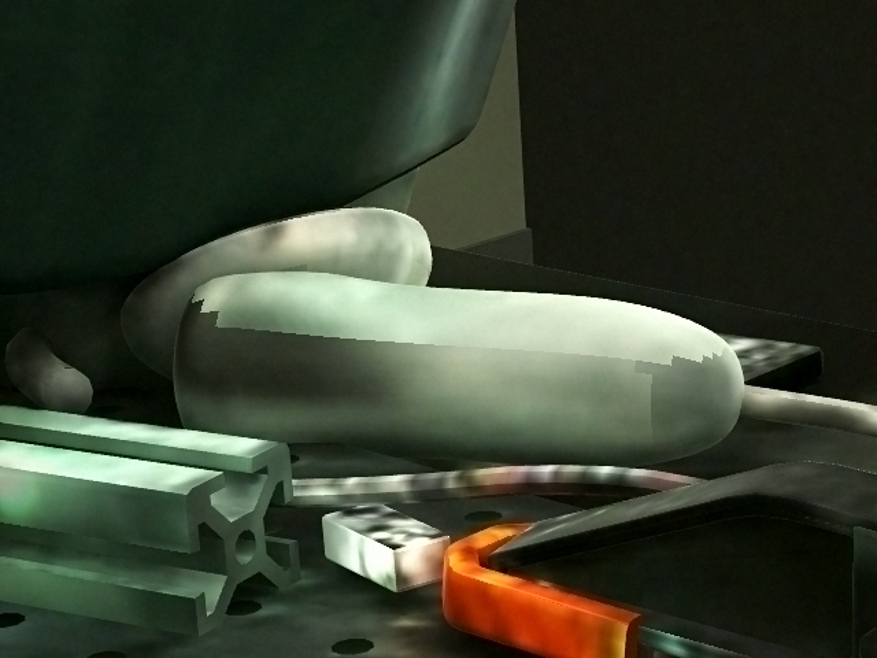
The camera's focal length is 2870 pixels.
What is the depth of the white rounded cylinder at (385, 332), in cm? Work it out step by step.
Actual size ≈ 11.4 cm
Opposite edges: (126, 299), (743, 378)
Size in pixels = √((743 − 126)² + (378 − 299)²) = 622 px
Depth = focal length × actual size ÷ size in pixels = 2870 × 11.4 ÷ 622 = 52.6 cm
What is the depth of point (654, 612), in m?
0.39
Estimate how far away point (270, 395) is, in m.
0.50
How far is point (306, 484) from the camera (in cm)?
43.8
